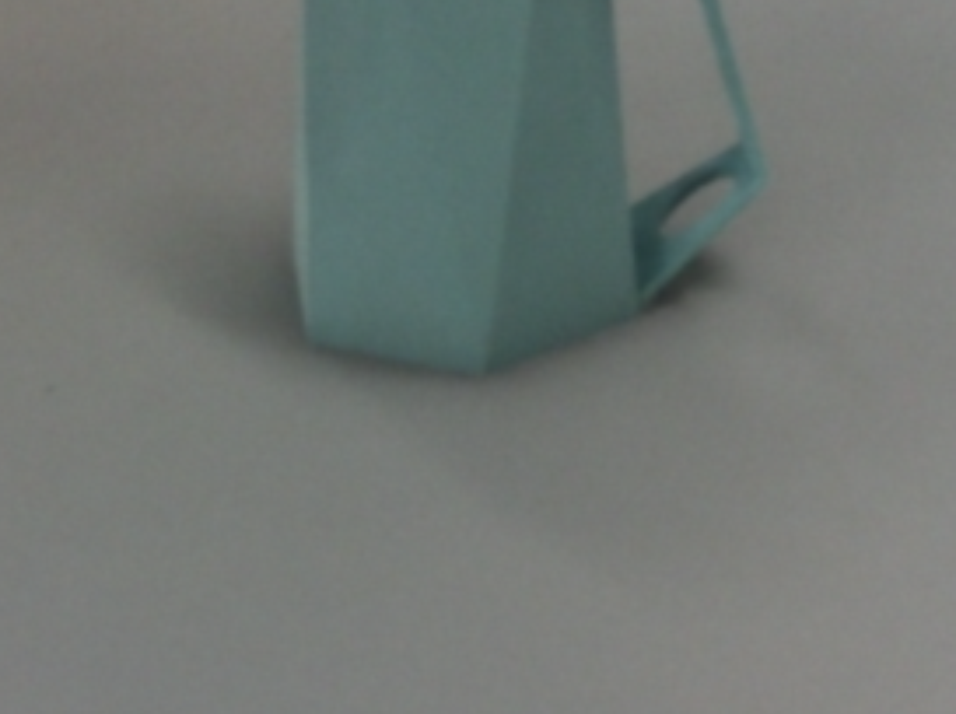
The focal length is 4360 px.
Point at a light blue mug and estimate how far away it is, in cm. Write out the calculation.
Position in the image: (397, 113)
Edges: (298, 94), (745, 94)
Apparent size = 745 - 298 = 447 px
Physical size ~ 10.1 cm
Distance = focal length * physical size / apparent size = 4360 * 10.1 / 447 = 98.5 cm
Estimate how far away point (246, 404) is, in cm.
96.9
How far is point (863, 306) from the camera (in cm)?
99.0
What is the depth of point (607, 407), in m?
0.958
